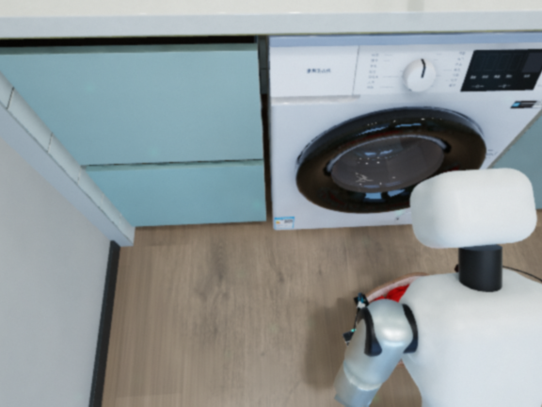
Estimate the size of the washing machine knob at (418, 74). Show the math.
Physical size ≈ 5.8 cm
Opposite edges: (408, 64), (429, 86)
Size in the image = √((429 − 408)² + (86 − 64)²) = 30 px
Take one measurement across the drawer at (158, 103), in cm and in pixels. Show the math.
Physical size ≈ 44.8 cm
Opposite edges: (30, 106), (260, 102)
Size in the image = √((260 − 30)² + (106 − 102)²) = 230 px
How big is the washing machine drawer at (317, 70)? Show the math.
Physical size ≈ 15.9 cm
Opposite edges: (270, 71), (354, 70)
Size in the image = √((354 − 270)² + (71 − 70)²) = 84 px
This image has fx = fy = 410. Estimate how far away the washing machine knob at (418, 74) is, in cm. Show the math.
Depth = focal length × physical size ÷ size in the image = 410 × 5.8 ÷ 30 = 79.3 cm
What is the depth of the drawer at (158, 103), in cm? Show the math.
Depth = focal length × physical size ÷ size in the image = 410 × 44.8 ÷ 230 = 79.9 cm
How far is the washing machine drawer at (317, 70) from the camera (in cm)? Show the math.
Depth = focal length × physical size ÷ size in the image = 410 × 15.9 ÷ 84 = 77.6 cm
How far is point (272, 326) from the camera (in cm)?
132.8
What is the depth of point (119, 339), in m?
1.293
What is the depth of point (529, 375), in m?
0.652
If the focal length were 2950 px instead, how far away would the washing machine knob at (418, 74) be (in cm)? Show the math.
Depth = focal length × physical size ÷ size in the image = 2950 × 5.8 ÷ 30 = 570.3 cm
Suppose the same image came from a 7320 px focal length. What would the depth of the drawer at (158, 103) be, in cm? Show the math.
Depth = focal length × physical size ÷ size in the image = 7320 × 44.8 ÷ 230 = 1425.8 cm
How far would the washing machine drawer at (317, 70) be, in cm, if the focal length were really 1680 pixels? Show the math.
Depth = focal length × physical size ÷ size in the image = 1680 × 15.9 ÷ 84 = 318.0 cm
